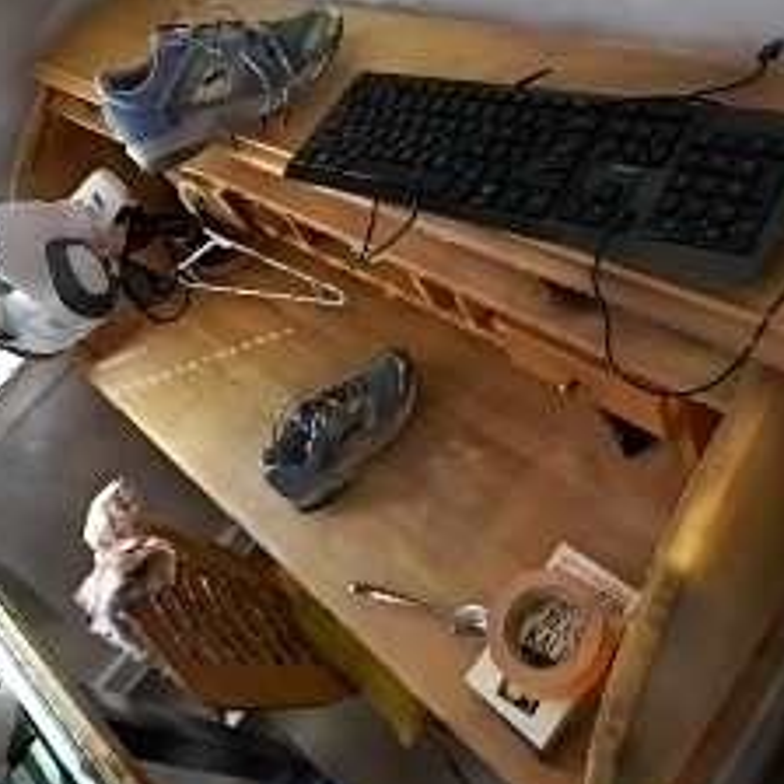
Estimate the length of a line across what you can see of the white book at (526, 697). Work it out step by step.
Physical size ≈ 10.7 cm
Opposite edges: (476, 664), (565, 724)
Size in the image = √((565 − 476)² + (724 − 664)²) = 107 px
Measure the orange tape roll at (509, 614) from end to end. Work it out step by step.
Physical size ≈ 12.3 cm
Opposite edges: (549, 567), (549, 699)
Size in the image = 699 − 567 = 132 px
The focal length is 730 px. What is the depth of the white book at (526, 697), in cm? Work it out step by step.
Depth = focal length × physical size ÷ size in the image = 730 × 10.7 ÷ 107 = 73.0 cm
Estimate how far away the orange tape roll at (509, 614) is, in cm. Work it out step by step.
Depth = focal length × physical size ÷ size in the image = 730 × 12.3 ÷ 132 = 68.0 cm
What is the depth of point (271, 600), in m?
1.231
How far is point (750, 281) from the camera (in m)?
0.432
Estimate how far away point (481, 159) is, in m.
0.574
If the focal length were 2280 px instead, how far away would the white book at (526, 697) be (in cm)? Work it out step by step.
Depth = focal length × physical size ÷ size in the image = 2280 × 10.7 ÷ 107 = 228.0 cm
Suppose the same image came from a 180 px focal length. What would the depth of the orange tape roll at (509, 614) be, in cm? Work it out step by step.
Depth = focal length × physical size ÷ size in the image = 180 × 12.3 ÷ 132 = 16.8 cm
